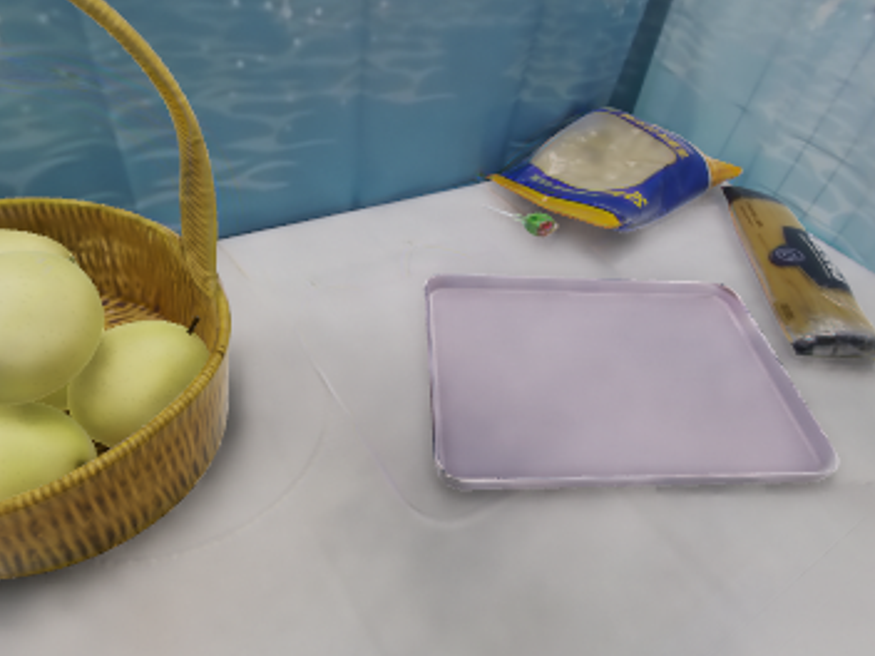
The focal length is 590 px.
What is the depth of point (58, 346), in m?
0.292
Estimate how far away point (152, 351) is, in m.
0.335
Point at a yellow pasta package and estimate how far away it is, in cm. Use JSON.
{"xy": [809, 294], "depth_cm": 54.8}
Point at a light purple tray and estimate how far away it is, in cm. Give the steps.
Pixel: (528, 346)
Endpoints: (430, 381), (792, 381)
Size in pixels = 792 - 430 = 362 px
Real size ≈ 30.0 cm
Depth = focal length * real size / size in pixels = 590 * 30.0 / 362 = 48.9 cm
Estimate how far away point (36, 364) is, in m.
0.286
